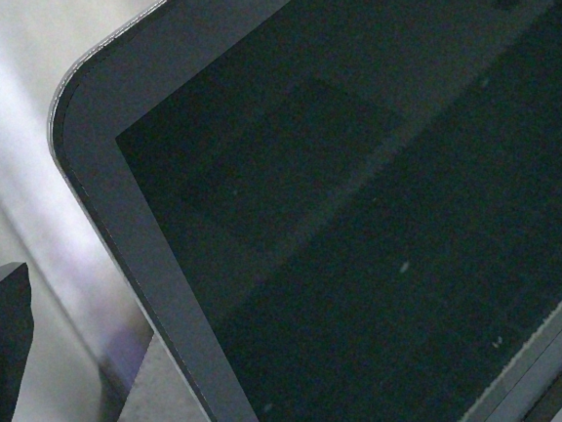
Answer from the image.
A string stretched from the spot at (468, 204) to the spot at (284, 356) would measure 5.8 cm.
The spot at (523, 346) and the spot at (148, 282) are 15.9 cm apart.
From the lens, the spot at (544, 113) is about 21.1 cm away.
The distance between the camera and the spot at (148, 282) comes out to 14.0 cm.
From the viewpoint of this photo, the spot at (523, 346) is 26.6 cm away.
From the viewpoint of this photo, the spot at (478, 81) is 18.4 cm away.
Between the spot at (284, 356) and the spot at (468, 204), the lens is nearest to the spot at (284, 356).
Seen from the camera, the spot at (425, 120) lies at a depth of 17.6 cm.
